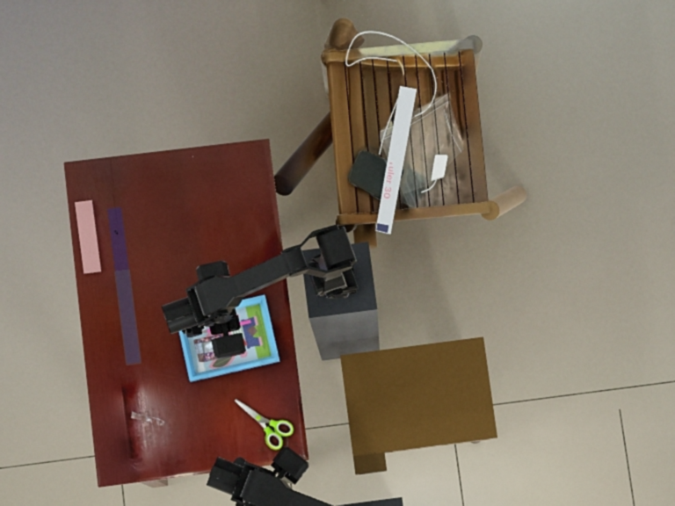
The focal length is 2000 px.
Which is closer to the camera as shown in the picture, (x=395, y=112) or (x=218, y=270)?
(x=218, y=270)

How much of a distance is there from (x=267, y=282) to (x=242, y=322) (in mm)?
383

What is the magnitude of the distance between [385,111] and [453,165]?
197mm

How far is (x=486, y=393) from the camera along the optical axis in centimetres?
440.0

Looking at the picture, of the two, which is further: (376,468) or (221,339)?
(376,468)

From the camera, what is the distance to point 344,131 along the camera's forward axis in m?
4.456

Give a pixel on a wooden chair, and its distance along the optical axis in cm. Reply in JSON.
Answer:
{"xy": [358, 114], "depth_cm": 446.1}

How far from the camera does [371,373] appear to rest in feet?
14.483

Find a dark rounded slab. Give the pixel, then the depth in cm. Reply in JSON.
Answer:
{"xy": [372, 169], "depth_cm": 442.2}

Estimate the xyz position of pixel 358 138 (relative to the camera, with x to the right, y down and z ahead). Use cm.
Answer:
(4.6, -25.6, 445.2)

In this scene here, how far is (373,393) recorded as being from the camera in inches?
173.52

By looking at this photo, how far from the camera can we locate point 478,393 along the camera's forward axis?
4401mm

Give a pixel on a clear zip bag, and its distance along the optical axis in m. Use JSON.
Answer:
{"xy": [444, 139], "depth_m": 4.442}

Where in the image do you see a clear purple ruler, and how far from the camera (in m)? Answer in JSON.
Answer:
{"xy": [123, 285], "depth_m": 4.054}

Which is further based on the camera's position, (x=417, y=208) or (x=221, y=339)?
(x=417, y=208)

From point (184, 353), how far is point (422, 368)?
64.0 centimetres

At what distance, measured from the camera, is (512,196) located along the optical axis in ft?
15.231

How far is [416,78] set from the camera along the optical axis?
176.03 inches

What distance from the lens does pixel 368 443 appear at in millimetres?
4389

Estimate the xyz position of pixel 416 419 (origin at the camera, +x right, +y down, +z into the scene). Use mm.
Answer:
(173, 366, 4395)

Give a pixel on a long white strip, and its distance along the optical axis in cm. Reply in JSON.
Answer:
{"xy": [393, 165], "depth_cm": 441.9}

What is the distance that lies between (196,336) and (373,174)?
63.4cm
